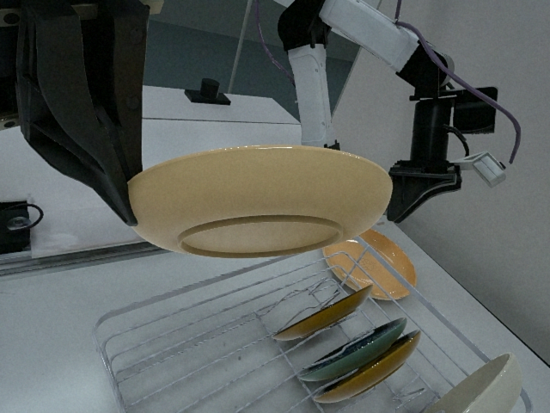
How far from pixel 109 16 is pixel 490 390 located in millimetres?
359

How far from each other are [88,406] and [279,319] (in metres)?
0.262

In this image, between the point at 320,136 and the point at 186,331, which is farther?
the point at 320,136

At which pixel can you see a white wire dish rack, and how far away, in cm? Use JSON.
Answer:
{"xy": [449, 326], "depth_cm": 45.1}

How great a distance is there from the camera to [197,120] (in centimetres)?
98.3

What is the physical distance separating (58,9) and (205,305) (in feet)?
1.403

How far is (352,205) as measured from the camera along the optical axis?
7.80 inches

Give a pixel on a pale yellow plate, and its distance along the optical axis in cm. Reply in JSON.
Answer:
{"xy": [232, 193], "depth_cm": 17.3}

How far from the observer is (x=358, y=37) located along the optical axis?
1.856ft

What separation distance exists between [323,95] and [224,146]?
33.9 centimetres

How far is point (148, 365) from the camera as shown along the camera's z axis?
40.6 centimetres

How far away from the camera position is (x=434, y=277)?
720mm

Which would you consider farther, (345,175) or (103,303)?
(103,303)

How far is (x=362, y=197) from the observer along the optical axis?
19.7 cm

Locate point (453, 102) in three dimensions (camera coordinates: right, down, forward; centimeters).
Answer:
(29.3, -17.0, 55.0)

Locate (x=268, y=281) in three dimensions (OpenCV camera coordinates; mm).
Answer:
(-11, 128, 569)

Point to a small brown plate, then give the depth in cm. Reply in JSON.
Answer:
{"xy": [334, 315], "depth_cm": 38.8}

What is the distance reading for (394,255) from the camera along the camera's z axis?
2.345ft

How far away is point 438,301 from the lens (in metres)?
0.661

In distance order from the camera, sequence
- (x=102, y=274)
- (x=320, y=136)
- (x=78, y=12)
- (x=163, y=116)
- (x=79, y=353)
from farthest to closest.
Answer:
1. (x=163, y=116)
2. (x=320, y=136)
3. (x=102, y=274)
4. (x=79, y=353)
5. (x=78, y=12)
